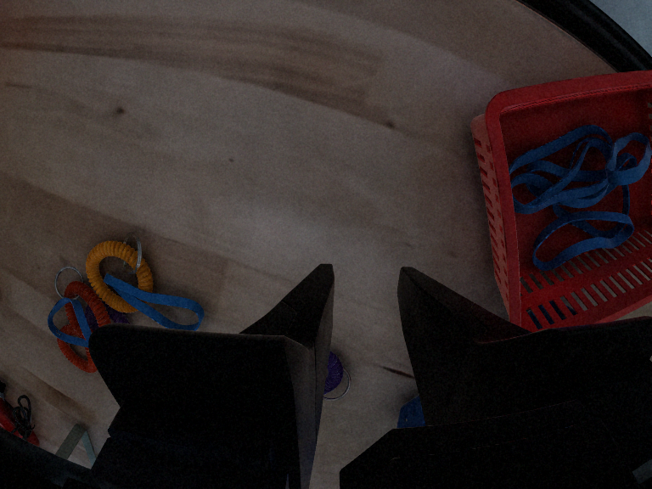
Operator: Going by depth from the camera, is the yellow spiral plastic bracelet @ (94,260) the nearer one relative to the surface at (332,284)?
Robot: No
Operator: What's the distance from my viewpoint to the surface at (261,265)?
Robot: 181 mm
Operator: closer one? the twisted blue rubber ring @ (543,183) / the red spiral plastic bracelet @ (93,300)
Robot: The twisted blue rubber ring
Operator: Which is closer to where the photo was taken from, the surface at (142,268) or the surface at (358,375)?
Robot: The surface at (142,268)
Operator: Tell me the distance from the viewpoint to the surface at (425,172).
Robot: 157 mm
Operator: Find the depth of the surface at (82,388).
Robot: 246 mm
